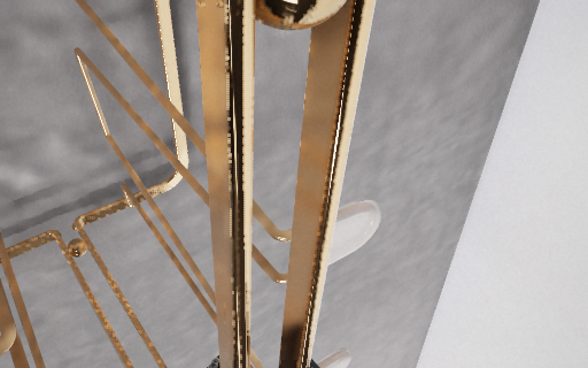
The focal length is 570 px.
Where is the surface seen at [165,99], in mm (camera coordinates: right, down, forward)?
(-35, -23, 156)

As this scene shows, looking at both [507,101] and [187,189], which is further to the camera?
[507,101]

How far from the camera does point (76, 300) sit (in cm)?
34.1

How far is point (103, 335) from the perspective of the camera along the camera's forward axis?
1.241ft

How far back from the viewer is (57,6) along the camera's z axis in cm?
22.4

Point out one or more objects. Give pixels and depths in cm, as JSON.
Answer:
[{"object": "gold wire cup holder", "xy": [325, 98], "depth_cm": 5.6}]

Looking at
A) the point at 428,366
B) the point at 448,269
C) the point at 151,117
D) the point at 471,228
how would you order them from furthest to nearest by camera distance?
the point at 428,366 → the point at 448,269 → the point at 471,228 → the point at 151,117

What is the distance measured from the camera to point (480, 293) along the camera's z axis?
2.190 feet

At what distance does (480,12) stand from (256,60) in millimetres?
182

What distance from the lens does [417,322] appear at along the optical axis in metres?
0.764

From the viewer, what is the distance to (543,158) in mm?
494

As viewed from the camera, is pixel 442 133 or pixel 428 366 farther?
pixel 428 366

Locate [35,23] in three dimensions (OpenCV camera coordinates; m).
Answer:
(-0.102, -0.063, 0.223)

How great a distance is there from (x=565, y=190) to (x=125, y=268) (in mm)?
368

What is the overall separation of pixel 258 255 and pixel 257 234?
25.9cm

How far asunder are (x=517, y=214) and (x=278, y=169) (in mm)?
293

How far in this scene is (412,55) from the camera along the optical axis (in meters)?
0.379

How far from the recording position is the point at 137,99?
0.899ft
